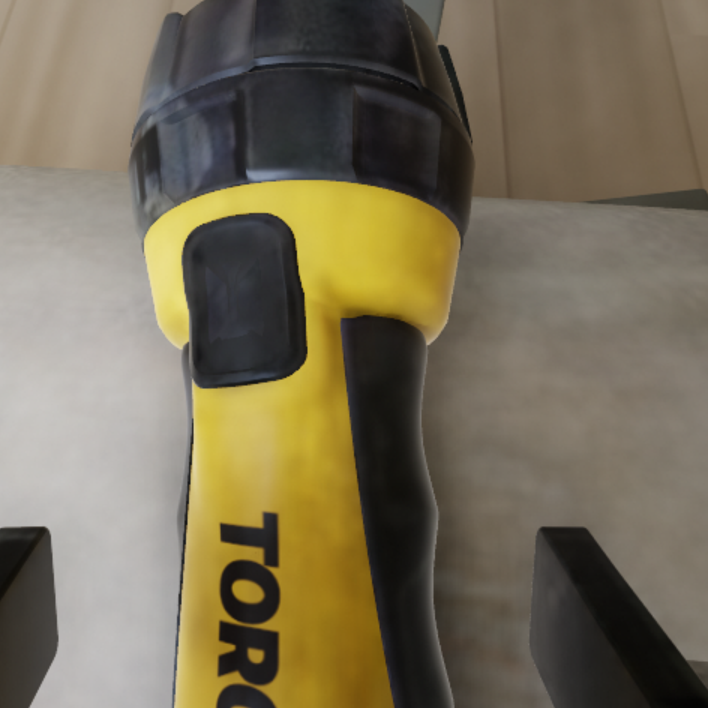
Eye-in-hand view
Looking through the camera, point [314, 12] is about 11.9 centimeters away.
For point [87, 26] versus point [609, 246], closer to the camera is point [609, 246].
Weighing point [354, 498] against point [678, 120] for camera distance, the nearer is point [354, 498].
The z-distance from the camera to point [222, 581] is 10.9 centimeters.
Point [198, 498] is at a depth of 11.6 centimeters.
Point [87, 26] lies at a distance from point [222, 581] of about 86.5 centimeters.
